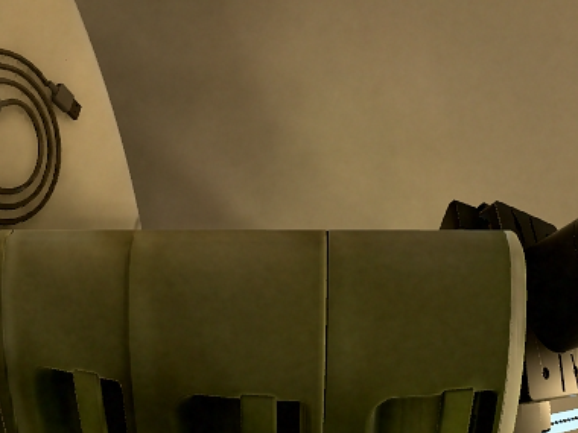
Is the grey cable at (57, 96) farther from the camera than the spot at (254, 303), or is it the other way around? grey cable at (57, 96)
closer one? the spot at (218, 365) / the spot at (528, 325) spot at (218, 365)
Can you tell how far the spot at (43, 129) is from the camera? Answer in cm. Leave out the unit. 22.0
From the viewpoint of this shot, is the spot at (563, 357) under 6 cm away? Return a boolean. False
